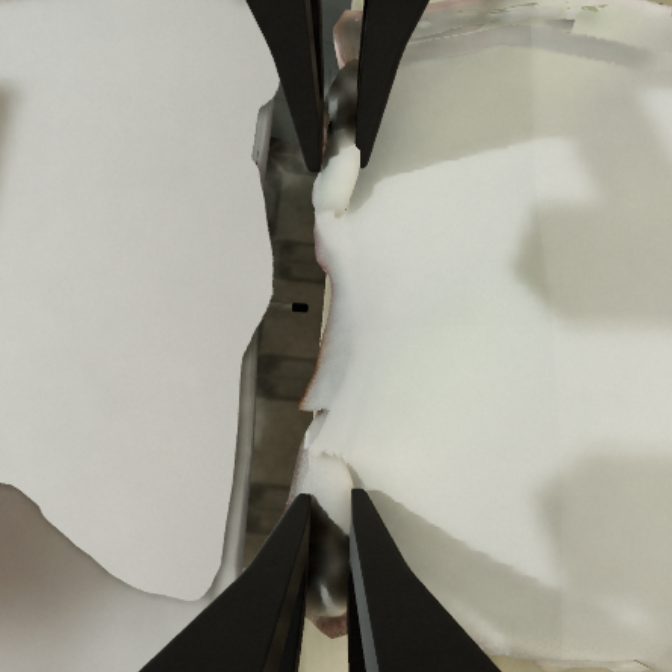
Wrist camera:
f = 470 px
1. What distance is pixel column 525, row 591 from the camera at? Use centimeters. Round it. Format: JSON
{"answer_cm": 10}
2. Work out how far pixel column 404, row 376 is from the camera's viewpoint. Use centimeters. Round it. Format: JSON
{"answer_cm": 12}
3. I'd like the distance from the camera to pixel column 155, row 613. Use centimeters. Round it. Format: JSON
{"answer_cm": 42}
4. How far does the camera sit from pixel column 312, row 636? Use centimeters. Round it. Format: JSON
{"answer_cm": 12}
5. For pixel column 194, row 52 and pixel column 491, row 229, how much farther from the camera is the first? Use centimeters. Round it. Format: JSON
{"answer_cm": 42}
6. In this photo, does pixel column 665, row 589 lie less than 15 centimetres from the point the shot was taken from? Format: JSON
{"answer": true}
